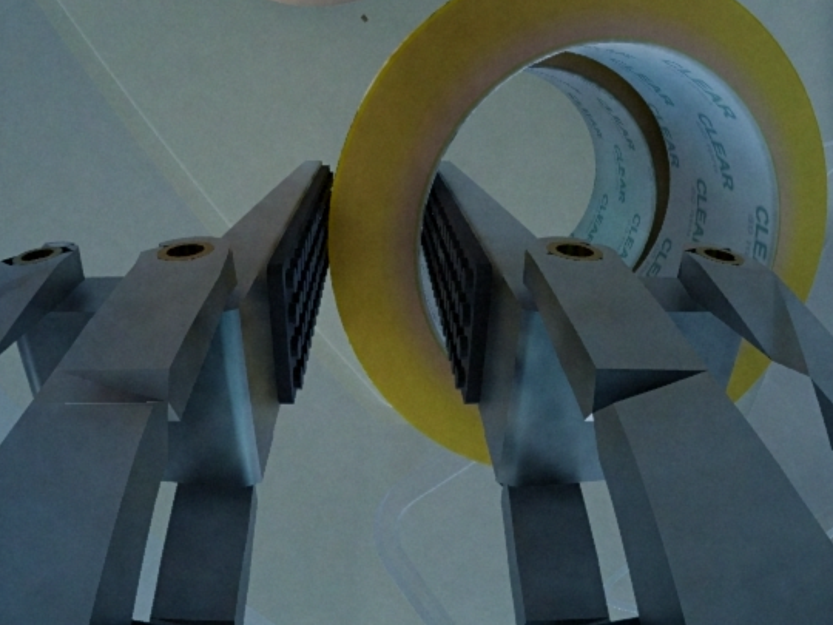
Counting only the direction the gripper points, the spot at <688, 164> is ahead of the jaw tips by 0.010 m.
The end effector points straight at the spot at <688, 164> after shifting 0.089 m right and 0.013 m up.
